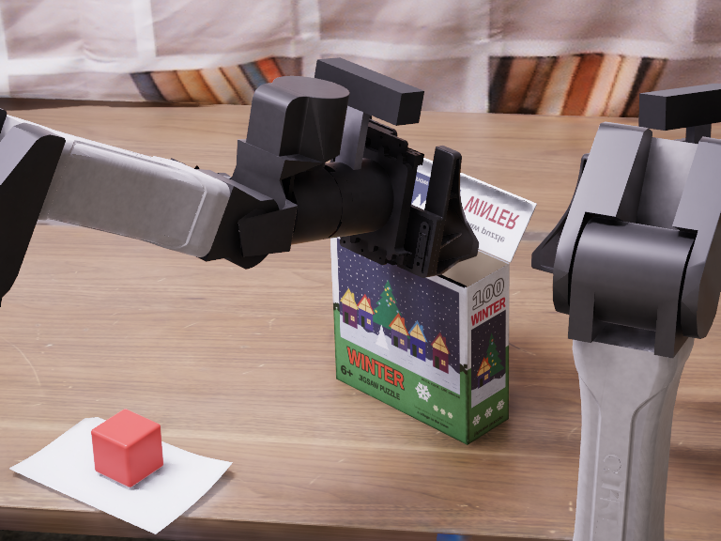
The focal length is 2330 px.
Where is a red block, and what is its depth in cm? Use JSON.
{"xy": [129, 435], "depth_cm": 186.4}
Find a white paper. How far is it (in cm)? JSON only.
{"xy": [175, 481], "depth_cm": 188.1}
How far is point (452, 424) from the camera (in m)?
1.920
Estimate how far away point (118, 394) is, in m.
1.999
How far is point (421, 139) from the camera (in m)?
2.401
